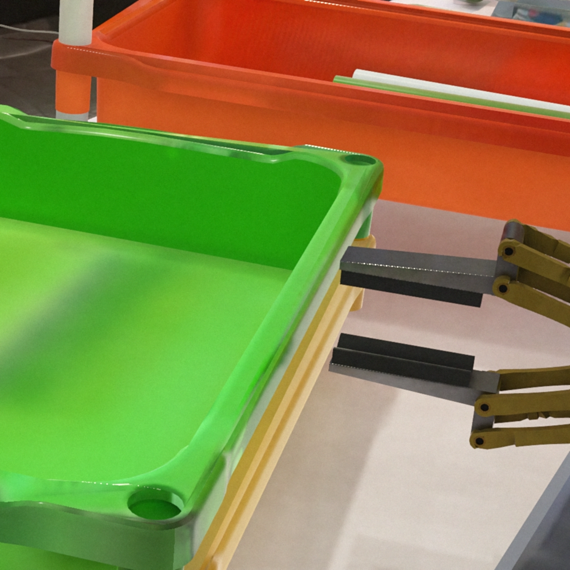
the white leg seen at x=79, y=33 camera distance: 95 cm.
the surface at x=48, y=277 depth: 85 cm.
dist the surface at x=331, y=155 to the white leg seen at x=79, y=33: 20 cm.
depth order the surface at x=160, y=306 vs the surface at x=491, y=56 - farther: The surface at x=491, y=56.
how much farther the surface at x=273, y=50 is than the surface at x=331, y=155: 34 cm.
the surface at x=52, y=436 camera depth: 68 cm.
depth reading for the surface at x=219, y=149: 89 cm.
the surface at x=160, y=306 distance from the surface at x=48, y=277: 7 cm.
